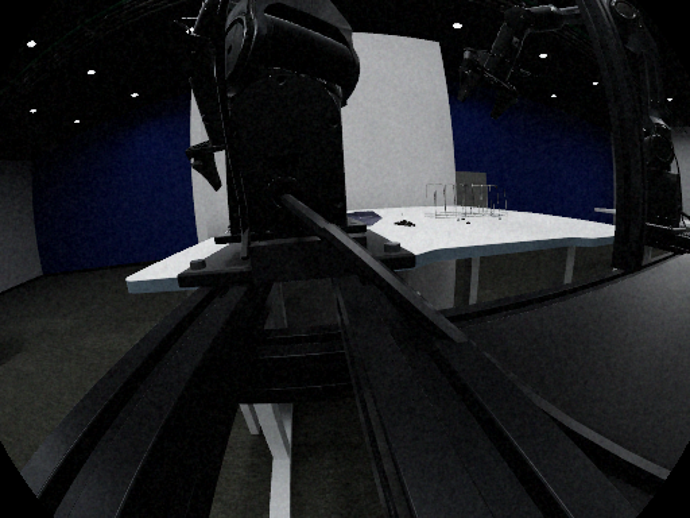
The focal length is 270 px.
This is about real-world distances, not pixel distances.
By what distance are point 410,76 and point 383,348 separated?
1.780m

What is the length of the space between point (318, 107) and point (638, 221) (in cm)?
29.5

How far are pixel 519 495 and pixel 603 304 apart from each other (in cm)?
15.7

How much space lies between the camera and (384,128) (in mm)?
1422

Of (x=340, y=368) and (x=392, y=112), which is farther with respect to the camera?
(x=392, y=112)

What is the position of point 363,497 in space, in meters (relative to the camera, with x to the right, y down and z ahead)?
(0.054, 0.704, 0.574)

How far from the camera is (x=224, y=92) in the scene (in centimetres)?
8.6

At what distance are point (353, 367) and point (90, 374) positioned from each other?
1.933 meters

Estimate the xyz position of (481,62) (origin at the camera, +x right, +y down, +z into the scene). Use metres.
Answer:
(0.295, -0.423, 0.418)

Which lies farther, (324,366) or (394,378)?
(324,366)

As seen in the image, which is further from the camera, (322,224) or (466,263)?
(466,263)

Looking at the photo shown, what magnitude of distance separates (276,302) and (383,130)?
1.112m

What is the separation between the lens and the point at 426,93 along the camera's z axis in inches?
55.07

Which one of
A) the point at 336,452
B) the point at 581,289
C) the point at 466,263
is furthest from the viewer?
the point at 466,263

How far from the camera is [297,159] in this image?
145mm

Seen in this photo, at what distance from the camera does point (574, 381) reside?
63mm

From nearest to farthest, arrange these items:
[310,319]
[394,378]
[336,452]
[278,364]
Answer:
[394,378], [278,364], [336,452], [310,319]

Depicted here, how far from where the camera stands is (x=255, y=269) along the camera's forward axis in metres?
0.122

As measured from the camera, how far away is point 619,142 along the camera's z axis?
5.74 inches

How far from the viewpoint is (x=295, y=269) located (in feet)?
0.409

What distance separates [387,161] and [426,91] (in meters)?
0.554

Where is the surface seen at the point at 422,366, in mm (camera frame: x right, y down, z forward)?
(20, 28, 63)

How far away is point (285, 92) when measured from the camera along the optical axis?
0.113m
